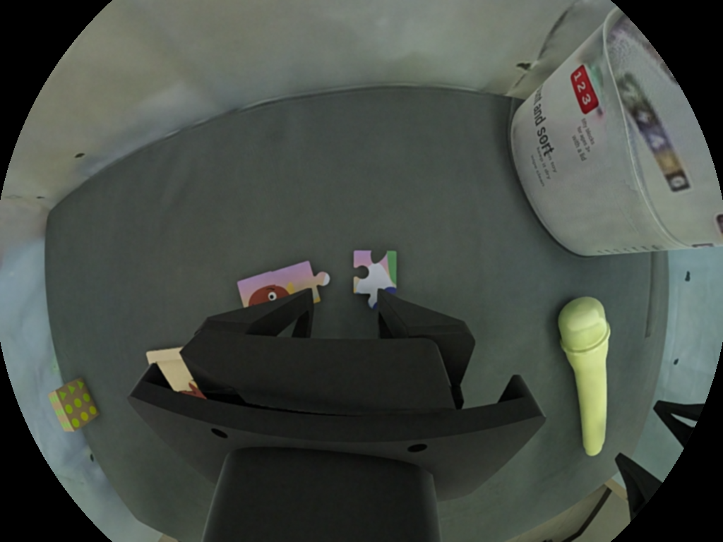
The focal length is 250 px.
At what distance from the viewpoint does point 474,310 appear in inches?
7.09

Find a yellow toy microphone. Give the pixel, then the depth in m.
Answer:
(582, 343), 0.143 m

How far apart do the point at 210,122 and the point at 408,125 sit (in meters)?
0.178

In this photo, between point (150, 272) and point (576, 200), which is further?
point (150, 272)

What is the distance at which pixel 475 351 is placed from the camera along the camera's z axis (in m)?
0.180

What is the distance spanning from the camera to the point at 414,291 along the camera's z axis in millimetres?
179

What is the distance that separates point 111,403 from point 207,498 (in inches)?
6.56

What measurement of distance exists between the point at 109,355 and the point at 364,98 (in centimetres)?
37.6

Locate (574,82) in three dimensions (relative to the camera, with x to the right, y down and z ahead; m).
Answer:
(0.137, -0.122, 0.088)

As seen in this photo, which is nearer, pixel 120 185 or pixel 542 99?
pixel 542 99

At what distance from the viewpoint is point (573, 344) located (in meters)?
0.150

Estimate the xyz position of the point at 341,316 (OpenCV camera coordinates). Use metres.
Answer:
(-0.014, 0.032, 0.178)

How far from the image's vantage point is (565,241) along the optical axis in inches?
6.68

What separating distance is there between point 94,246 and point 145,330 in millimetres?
132

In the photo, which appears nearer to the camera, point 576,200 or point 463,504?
point 576,200

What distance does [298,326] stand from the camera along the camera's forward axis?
126 mm

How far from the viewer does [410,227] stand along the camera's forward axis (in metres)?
0.179

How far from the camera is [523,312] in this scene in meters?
0.181
